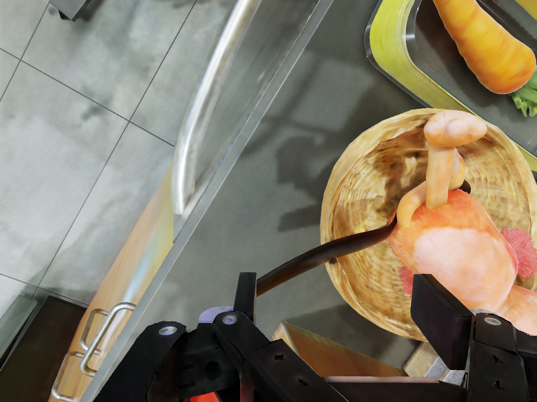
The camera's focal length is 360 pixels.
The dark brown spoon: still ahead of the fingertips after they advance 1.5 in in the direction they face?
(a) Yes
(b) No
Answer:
a
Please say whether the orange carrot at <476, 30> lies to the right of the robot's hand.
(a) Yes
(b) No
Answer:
a
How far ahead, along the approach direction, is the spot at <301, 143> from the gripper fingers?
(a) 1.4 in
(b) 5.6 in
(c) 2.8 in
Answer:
b
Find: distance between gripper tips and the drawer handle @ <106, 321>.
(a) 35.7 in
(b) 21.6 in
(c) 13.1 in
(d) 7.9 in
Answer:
c
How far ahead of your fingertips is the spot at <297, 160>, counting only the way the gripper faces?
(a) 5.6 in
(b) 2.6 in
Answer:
a
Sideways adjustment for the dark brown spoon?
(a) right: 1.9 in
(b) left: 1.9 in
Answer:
a
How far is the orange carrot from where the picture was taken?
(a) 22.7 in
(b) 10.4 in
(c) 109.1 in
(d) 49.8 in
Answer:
b
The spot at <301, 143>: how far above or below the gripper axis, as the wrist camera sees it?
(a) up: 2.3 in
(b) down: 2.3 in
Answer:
a
